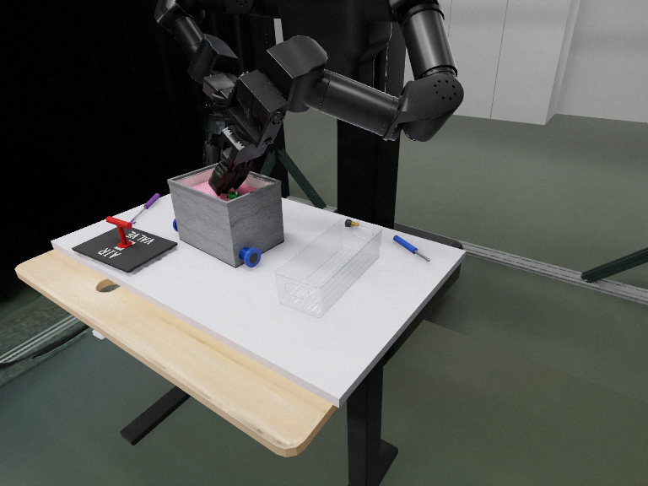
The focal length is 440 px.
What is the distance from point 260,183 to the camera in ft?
3.191

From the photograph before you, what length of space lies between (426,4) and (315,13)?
0.280 m

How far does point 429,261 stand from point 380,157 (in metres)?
0.533

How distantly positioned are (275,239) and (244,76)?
0.362m

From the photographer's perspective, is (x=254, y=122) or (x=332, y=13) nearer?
(x=254, y=122)

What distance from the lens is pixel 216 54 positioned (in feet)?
3.827

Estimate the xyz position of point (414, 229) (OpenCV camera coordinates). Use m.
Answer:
(0.353, -0.051, 1.711)

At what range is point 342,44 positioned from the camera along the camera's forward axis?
3.413ft

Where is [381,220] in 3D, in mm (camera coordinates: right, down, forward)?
(196, -76, 1489)

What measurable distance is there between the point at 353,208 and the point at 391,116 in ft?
2.217

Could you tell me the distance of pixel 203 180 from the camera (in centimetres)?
101.9

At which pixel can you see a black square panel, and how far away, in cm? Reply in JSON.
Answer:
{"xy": [142, 248], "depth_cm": 96.8}

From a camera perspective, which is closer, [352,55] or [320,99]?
[320,99]

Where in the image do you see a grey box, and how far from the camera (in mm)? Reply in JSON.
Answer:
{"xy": [204, 213], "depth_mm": 912}

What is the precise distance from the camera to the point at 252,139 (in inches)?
31.59

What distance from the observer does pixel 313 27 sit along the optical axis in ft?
3.487

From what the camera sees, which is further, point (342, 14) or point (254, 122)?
point (342, 14)

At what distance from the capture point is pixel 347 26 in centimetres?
101.1

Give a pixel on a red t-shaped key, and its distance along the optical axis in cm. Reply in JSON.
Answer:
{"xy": [112, 220], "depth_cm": 95.4}

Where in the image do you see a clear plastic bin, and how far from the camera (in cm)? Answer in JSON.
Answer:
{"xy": [309, 291], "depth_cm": 74.6}

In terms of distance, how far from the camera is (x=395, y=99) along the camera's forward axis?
805 millimetres
